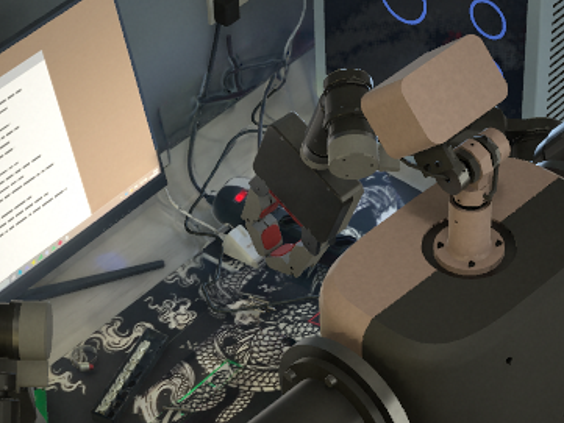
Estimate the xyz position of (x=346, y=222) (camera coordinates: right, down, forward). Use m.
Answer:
(0.082, 0.014, 2.630)

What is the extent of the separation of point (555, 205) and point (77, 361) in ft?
2.987

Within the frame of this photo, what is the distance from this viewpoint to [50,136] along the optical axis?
264.8cm

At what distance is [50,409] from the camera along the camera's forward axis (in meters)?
2.638

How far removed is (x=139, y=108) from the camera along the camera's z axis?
2.755 meters

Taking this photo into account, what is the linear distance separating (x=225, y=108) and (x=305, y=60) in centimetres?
16.6

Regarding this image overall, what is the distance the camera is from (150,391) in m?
2.656

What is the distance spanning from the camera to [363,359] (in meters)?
1.876

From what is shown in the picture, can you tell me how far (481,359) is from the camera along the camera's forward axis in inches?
74.06

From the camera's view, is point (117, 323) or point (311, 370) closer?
point (311, 370)

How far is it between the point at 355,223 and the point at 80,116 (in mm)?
443

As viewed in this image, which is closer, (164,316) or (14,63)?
(14,63)

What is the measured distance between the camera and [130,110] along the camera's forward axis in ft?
8.998

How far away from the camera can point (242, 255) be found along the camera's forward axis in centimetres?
281.9

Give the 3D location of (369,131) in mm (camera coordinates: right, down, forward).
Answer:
(102, -93, 2391)

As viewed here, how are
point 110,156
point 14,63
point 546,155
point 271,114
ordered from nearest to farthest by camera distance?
point 546,155, point 14,63, point 110,156, point 271,114

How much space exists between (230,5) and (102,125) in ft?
1.185

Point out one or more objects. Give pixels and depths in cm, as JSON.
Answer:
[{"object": "long black tray", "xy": [146, 359], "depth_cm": 269.5}]
